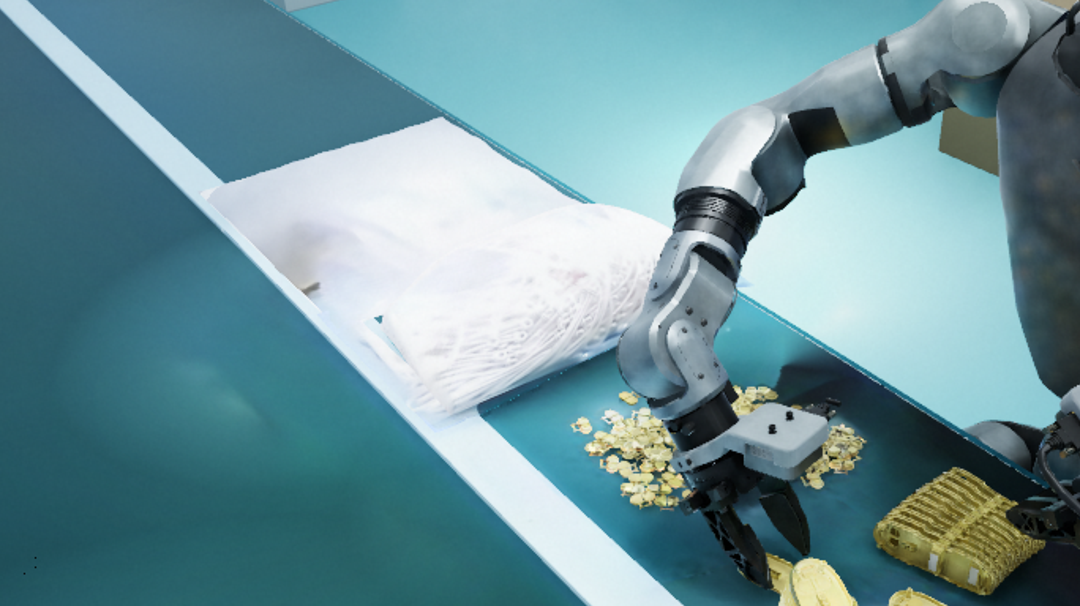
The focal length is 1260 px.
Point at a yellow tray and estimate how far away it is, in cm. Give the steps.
Pixel: (943, 556)
Edge pixels: (873, 529), (994, 584)
Apparent size = sqrt((994 - 873)^2 + (584 - 529)^2) = 133 px
Real size: about 9.9 cm
Distance from the camera = focal length * real size / apparent size = 1260 * 9.9 / 133 = 93.8 cm
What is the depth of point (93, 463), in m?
1.102
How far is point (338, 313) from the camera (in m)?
1.265
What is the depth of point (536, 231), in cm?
122.7
